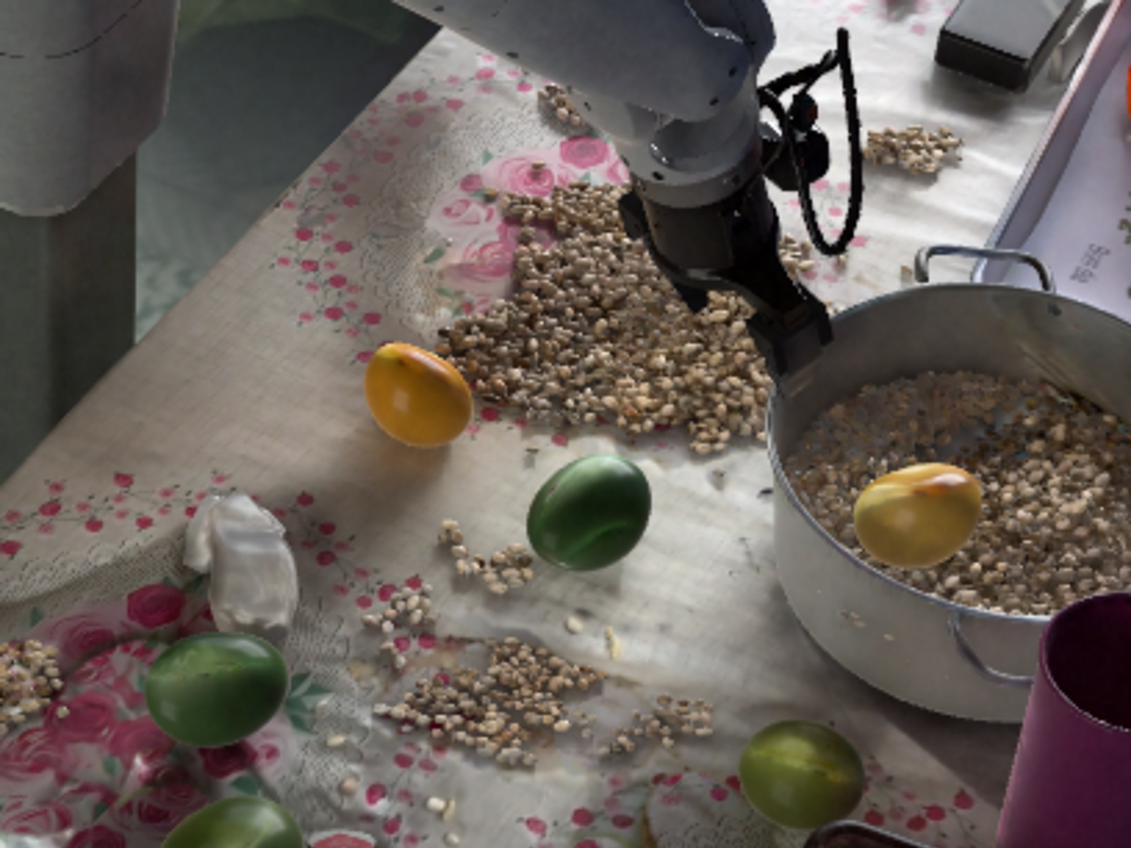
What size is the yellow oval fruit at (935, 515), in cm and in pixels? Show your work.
Physical size ≈ 7.3 cm
Edge pixels: (853, 515), (980, 515)
Size in the image = 980 − 853 = 127 px
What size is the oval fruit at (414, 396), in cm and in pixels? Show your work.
Physical size ≈ 6.9 cm
Edge pixels: (366, 372), (467, 423)
Size in the image = √((467 − 366)² + (423 − 372)²) = 113 px
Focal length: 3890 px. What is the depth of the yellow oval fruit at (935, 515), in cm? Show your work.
Distance from the camera = focal length × physical size ÷ size in the image = 3890 × 7.3 ÷ 127 = 223.6 cm
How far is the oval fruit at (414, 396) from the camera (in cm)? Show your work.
Distance from the camera = focal length × physical size ÷ size in the image = 3890 × 6.9 ÷ 113 = 237.5 cm
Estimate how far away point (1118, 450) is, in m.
2.34
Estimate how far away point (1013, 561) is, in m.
2.28
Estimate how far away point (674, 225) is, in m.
2.13
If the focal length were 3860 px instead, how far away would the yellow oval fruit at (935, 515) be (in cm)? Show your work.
Distance from the camera = focal length × physical size ÷ size in the image = 3860 × 7.3 ÷ 127 = 221.9 cm
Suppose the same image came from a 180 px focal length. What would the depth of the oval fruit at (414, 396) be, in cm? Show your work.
Distance from the camera = focal length × physical size ÷ size in the image = 180 × 6.9 ÷ 113 = 11.0 cm
